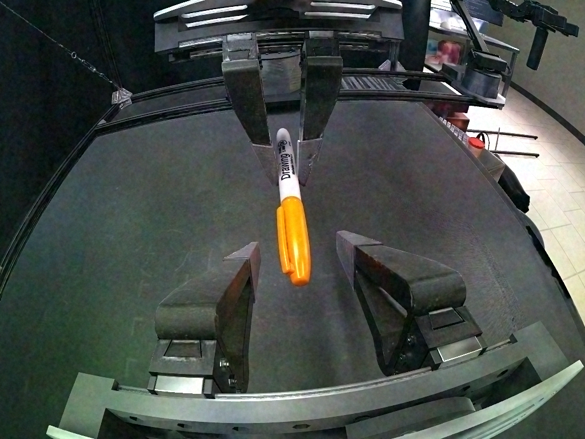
How far away does pixel (269, 128) sit from the point where this was shot?
Options: 4119 mm | 457 mm | 1979 mm | 951 mm
Answer: 457 mm
The orange pen cap at pixel (287, 223) further away than the marker pen at pixel (283, 158)?
Options: Yes | No
Answer: No
Tell me the distance from the viewpoint to pixel (201, 378).
Options: 30 mm | 62 mm
Answer: 62 mm
Given pixel (2, 196) and pixel (468, 326), return the one farther from the camera.
Options: pixel (2, 196) | pixel (468, 326)
Answer: pixel (2, 196)
For pixel (267, 363) and pixel (528, 335), whose distance to the camera is larger?
Options: pixel (528, 335) | pixel (267, 363)
Answer: pixel (267, 363)
Determine the distance from the marker pen at pixel (283, 158) to the orange pen cap at pixel (287, 223).
Options: 110 mm | 58 mm | 210 mm
Answer: 58 mm
For this image, determine the depth of pixel (328, 92).
Options: 141 mm | 208 mm
Answer: 141 mm
